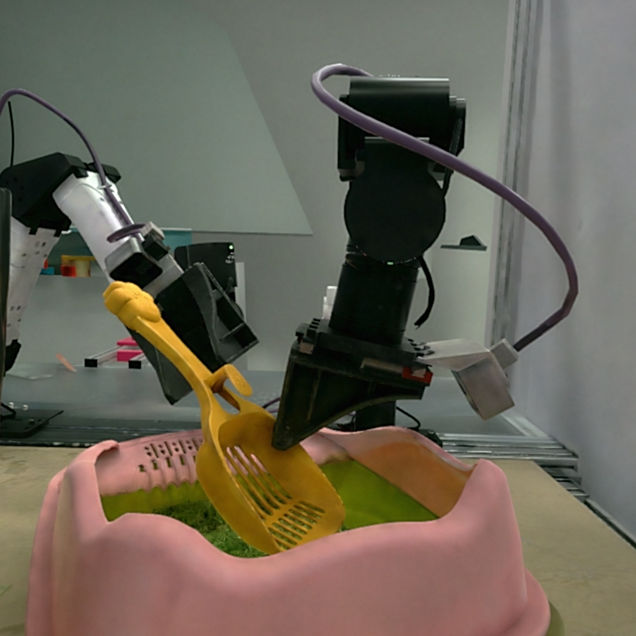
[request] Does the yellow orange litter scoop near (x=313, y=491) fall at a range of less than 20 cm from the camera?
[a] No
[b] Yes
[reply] [a]
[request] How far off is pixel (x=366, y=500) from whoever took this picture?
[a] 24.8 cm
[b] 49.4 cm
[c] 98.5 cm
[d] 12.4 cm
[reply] [b]
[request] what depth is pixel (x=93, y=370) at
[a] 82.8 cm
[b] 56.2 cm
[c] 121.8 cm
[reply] [c]
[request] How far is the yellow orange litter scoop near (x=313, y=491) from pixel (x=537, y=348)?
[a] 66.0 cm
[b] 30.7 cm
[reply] [a]
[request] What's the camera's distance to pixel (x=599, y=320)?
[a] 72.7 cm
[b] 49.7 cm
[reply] [a]
